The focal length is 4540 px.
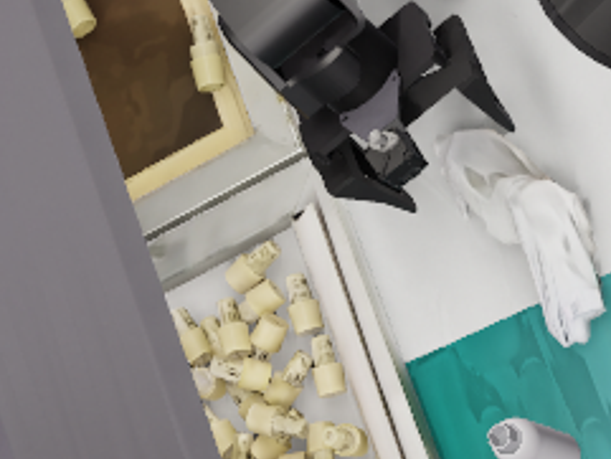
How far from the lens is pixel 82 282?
2143 millimetres

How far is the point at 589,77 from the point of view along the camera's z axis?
293.9cm

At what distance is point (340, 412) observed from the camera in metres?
2.975

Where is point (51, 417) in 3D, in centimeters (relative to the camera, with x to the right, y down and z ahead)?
(-11.9, 8.8, 213.9)

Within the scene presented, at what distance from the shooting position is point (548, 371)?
2.915 m

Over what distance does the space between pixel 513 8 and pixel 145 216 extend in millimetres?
289

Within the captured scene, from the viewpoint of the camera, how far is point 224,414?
3020mm

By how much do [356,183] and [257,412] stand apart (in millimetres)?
202

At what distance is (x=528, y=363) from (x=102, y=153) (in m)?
0.798

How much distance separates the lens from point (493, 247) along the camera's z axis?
2949 millimetres

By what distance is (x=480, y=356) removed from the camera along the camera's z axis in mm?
2940

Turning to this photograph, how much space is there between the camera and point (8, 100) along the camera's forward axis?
218.1 centimetres

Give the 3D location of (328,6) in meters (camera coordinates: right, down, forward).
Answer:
(0.014, -0.136, 2.764)
